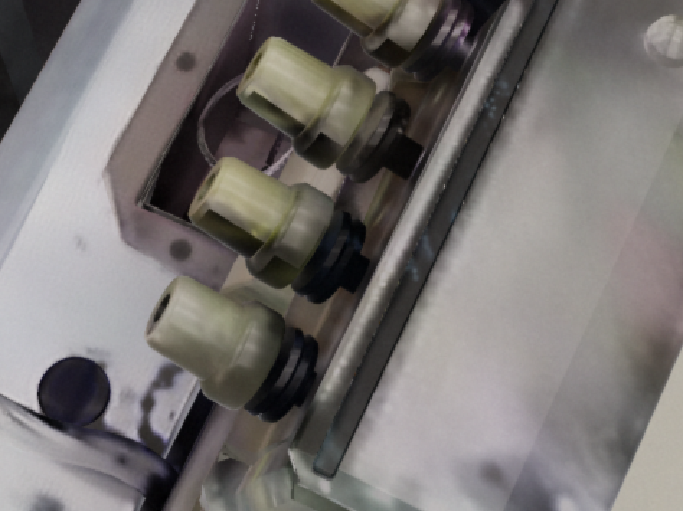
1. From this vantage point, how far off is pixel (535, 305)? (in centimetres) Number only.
38.9
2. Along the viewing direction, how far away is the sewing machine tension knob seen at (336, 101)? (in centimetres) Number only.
41.8
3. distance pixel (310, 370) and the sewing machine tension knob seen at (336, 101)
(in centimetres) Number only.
6.9
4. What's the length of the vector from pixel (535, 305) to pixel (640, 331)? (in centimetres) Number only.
2.6
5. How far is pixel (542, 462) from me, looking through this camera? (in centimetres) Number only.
37.9
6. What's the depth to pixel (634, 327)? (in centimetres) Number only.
39.2
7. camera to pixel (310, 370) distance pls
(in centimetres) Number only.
40.5
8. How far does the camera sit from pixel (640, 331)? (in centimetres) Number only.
39.2
